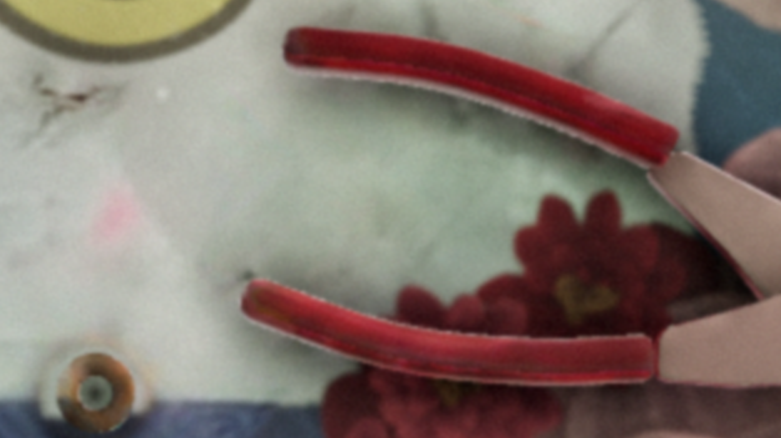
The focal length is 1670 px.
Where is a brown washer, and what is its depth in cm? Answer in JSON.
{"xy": [90, 364], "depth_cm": 30.8}
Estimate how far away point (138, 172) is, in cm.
31.3
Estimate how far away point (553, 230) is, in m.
0.30
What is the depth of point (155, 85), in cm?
31.4
